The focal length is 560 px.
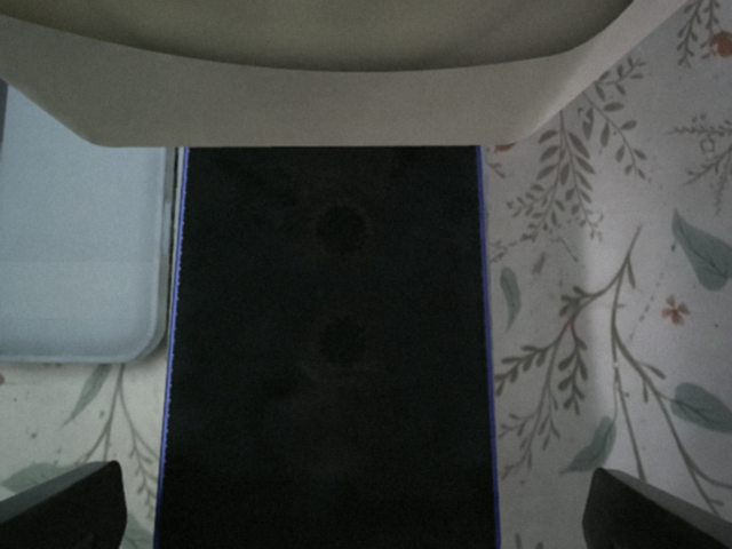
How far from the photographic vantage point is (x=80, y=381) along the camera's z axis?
213 millimetres

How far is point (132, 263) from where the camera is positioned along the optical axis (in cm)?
21.7

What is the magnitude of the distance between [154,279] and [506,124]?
20.5 cm

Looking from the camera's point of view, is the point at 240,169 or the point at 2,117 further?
the point at 2,117

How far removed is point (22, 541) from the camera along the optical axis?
75 mm

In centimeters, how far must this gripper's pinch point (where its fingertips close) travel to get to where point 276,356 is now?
3.4

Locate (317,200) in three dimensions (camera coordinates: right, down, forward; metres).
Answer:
(-0.011, -0.017, 0.131)

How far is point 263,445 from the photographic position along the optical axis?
0.118 m

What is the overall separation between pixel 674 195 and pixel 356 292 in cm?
16.3

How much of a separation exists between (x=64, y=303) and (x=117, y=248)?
29mm

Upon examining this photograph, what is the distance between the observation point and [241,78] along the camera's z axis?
0.057 feet

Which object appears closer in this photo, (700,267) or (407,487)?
(407,487)

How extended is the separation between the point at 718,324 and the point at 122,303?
230mm

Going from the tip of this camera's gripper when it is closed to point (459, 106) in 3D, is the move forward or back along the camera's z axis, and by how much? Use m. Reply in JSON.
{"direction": "back", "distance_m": 0.085}

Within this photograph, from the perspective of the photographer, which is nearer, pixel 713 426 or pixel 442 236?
pixel 442 236

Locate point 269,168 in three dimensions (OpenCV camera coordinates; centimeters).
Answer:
(-2.3, -2.5, 13.2)

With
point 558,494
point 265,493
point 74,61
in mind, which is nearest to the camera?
point 74,61

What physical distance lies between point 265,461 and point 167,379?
28mm

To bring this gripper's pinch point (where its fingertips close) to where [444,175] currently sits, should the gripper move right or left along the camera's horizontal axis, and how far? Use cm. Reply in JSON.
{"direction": "right", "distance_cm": 2.1}

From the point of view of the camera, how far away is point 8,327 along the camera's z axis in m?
0.214

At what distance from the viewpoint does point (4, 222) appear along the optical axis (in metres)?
0.219

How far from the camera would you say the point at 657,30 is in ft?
0.767

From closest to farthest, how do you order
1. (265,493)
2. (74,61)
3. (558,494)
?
(74,61)
(265,493)
(558,494)

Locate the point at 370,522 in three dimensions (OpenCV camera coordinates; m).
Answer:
(0.001, 0.051, 0.115)

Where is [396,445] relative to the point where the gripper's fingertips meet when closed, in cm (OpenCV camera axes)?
(0.9, -0.5, 1.4)

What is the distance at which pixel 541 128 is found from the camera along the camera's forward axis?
0.227 meters

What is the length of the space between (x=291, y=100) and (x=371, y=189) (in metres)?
0.114
